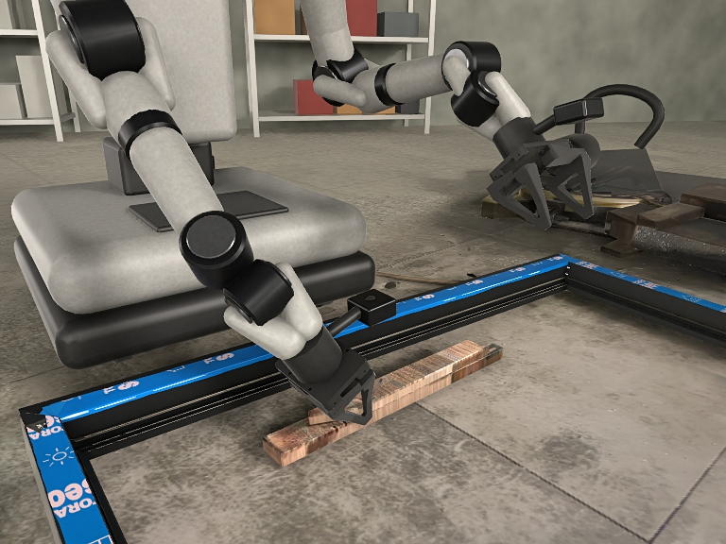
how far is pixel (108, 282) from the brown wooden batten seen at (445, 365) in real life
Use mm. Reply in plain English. It's about 438 mm.
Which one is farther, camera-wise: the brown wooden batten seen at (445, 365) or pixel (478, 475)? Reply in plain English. My answer is the brown wooden batten seen at (445, 365).
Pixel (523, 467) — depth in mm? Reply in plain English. Depth: 595 mm.
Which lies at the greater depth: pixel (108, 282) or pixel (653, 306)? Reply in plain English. Pixel (653, 306) is deeper.
